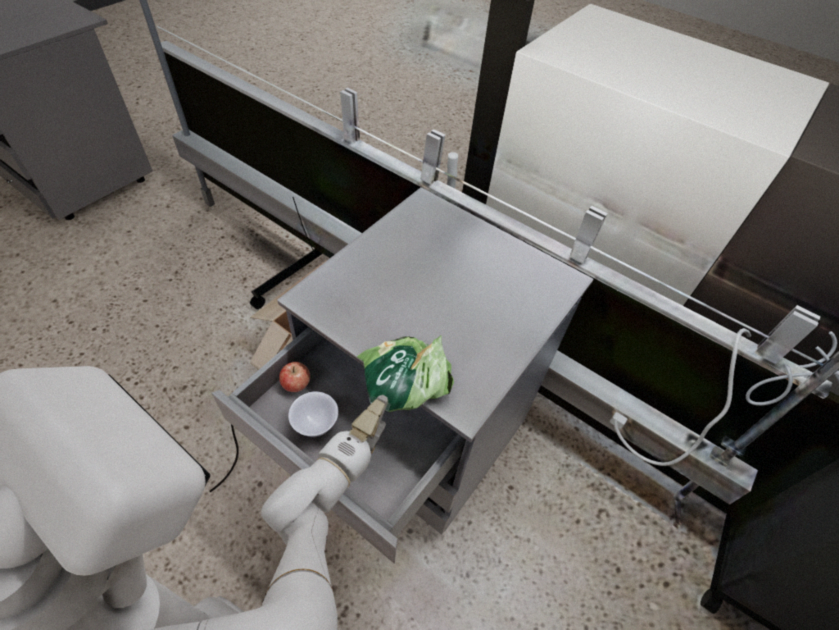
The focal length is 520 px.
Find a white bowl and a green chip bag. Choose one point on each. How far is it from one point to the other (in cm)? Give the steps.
White bowl: pixel (303, 413), depth: about 134.1 cm
Green chip bag: pixel (415, 368), depth: about 112.9 cm
Difference across the image: about 32.3 cm
Depth difference = 134.1 - 112.9 = 21.2 cm
Distance = sqrt(difference across the image^2 + depth difference^2) = sqrt(32.3^2 + 21.2^2) = 38.6 cm
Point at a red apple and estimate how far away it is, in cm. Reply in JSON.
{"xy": [296, 381], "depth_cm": 135.2}
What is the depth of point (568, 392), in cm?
170.2
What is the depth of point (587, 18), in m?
1.719
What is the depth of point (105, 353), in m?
2.098
